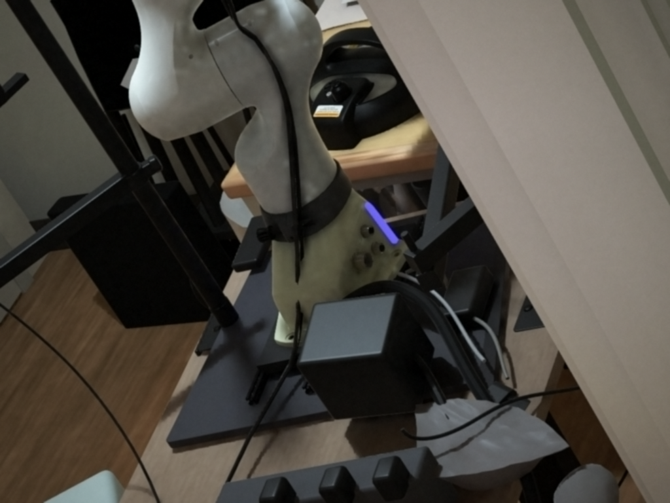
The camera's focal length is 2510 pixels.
Which has the larger depth value, the surface at 226,230 or the surface at 256,140?
A: the surface at 226,230 B: the surface at 256,140
A
How far is the cable near 425,373 from me, looking through this camera?
A: 4.53 m B: 1.96 m C: 2.98 m D: 1.29 m
C
Verify: the surface at 397,140 has smaller depth from the camera than the black box near 373,376.
A: Yes B: No
B
